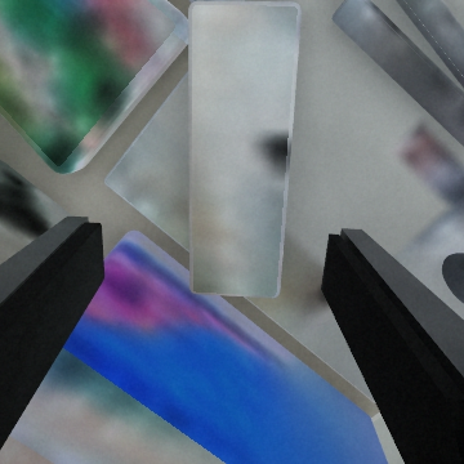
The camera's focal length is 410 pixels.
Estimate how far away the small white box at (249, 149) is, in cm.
14.2
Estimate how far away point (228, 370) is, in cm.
14.1
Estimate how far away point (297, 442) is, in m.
0.137
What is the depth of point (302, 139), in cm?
15.4
